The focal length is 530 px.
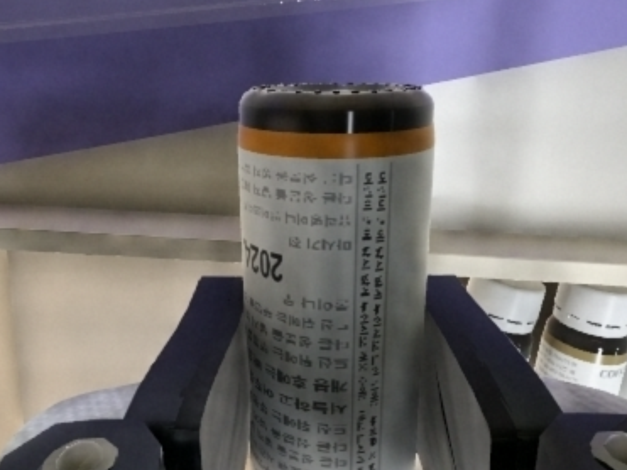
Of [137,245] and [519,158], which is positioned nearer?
[137,245]

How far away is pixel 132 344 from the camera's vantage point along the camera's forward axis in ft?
0.59

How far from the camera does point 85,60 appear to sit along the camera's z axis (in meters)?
0.15

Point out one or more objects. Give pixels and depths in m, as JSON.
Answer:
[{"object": "white-labeled bottle", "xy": [374, 174], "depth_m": 0.055}]

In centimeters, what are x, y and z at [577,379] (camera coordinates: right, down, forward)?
(7.7, 4.2, 16.0)

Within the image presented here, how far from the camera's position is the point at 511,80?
16.0cm

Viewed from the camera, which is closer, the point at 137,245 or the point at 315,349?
the point at 315,349

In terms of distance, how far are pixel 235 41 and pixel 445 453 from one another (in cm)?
12.8

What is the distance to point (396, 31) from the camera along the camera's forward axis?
0.504 ft

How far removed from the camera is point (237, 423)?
0.06 metres

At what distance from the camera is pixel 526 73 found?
0.16 metres

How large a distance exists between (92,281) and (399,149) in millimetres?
146

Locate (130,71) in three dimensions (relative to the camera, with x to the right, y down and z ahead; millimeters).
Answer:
(-54, -49, 156)

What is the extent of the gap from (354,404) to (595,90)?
0.14m

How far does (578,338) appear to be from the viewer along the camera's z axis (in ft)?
0.52

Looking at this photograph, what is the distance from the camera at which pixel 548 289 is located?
177 millimetres

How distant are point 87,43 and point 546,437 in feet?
0.52

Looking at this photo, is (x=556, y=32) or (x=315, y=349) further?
(x=556, y=32)
